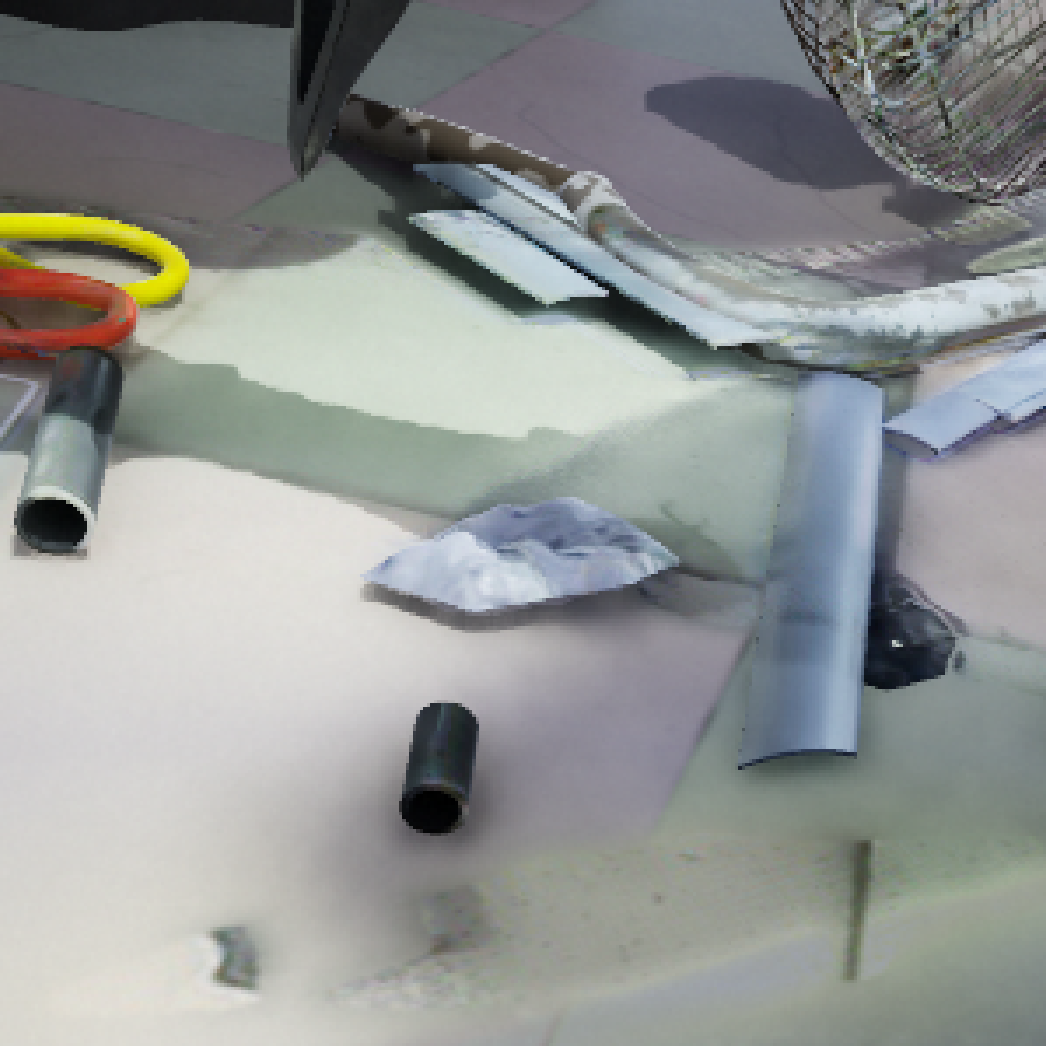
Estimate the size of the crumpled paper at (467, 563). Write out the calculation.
True size ~ 9.4 cm
Edge pixels: (366, 580), (650, 535)
Apparent size = sqrt((650 - 366)**2 + (580 - 535)**2) = 288 px
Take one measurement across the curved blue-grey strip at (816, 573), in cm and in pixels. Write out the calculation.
True size ~ 3.6 cm
Edge pixels: (769, 568), (870, 580)
Apparent size = sqrt((870 - 769)**2 + (580 - 568)**2) = 102 px
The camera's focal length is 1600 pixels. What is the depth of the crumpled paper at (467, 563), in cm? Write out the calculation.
Distance = focal length * true size / apparent size = 1600 * 9.4 / 288 = 52.2 cm
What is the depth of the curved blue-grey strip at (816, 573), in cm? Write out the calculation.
Distance = focal length * true size / apparent size = 1600 * 3.6 / 102 = 56.5 cm
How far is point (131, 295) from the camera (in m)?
0.63
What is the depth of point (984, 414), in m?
0.68
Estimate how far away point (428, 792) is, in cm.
43.8
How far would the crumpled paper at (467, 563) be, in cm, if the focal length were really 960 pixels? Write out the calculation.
Distance = focal length * true size / apparent size = 960 * 9.4 / 288 = 31.3 cm
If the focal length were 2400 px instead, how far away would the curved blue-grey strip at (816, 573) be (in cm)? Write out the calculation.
Distance = focal length * true size / apparent size = 2400 * 3.6 / 102 = 84.7 cm
